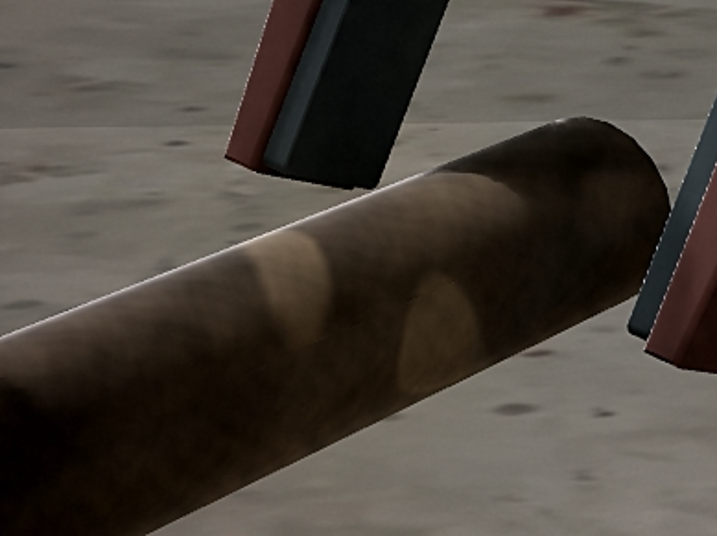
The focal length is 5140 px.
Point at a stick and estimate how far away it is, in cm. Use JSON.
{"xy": [465, 262], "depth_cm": 52.1}
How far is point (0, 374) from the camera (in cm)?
47.0
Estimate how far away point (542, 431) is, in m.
1.54
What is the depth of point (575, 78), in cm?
197.2
